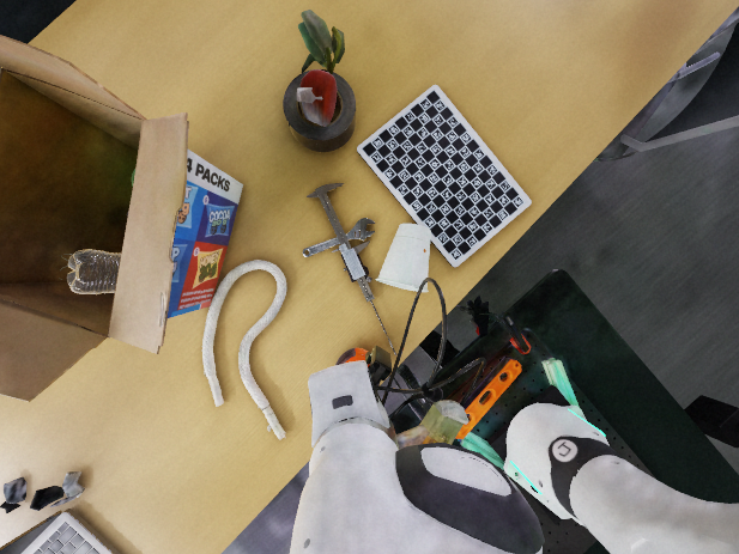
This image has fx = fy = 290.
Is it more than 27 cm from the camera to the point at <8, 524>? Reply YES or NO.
YES
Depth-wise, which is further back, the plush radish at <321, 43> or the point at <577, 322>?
the point at <577, 322>
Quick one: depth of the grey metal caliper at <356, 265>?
roughly 53.8 cm
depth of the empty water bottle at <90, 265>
roughly 36.8 cm
